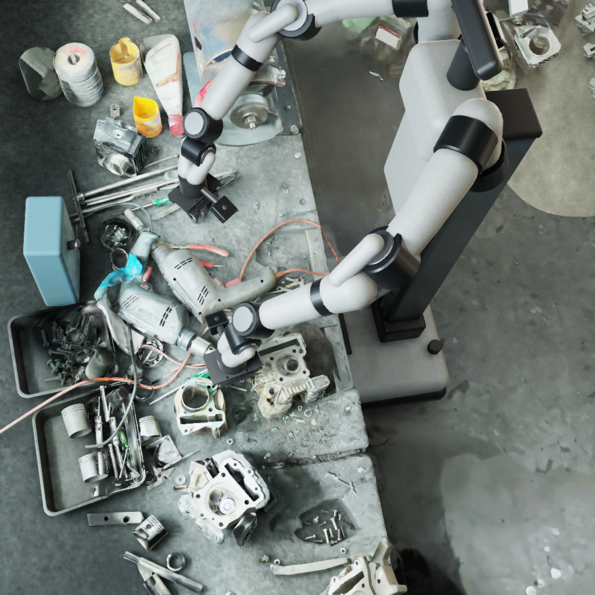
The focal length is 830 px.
Which is closer: the grey power drill at (204, 292), point (11, 21)? Use a full sentence.
When the grey power drill at (204, 292) and point (11, 21) are compared by distance to the camera, the closer is the grey power drill at (204, 292).
If you stretched a string from the teal canister at (40, 254) straight to the grey power drill at (204, 292), how long would it be in meters? Use a full sentence.
The vector from the teal canister at (40, 254) to the grey power drill at (204, 292) has a length of 0.4 m.
Range to point (202, 278) in meters? Use a full sentence.
The picture puts point (202, 278) at a depth of 1.8 m.
Depth check: which is nearer the camera, point (484, 361) or point (360, 0)? Use a full sentence.
Of point (484, 361) and point (360, 0), the one in front from the camera's view is point (360, 0).
Let me know the depth of the engine cylinder block at (214, 411). Answer in meters. Use a full sentence.
From the lens, the engine cylinder block at (214, 411) is about 1.6 m away.
Estimate the camera's range to the teal canister at (40, 254). Answer in meters. Use a full sentence.
The camera is separated from the teal canister at (40, 254) by 1.5 m.
Please compute the straight-line distance between the engine cylinder block at (214, 411) and point (11, 21). Answer in meters. Use a full sentence.
A straight line from the engine cylinder block at (214, 411) to point (11, 21) would be 1.1 m long.
Does the dark grey cylinder at (99, 366) sit beyond the 1 m mark from the camera? Write 1 for yes and 0 for no.
1
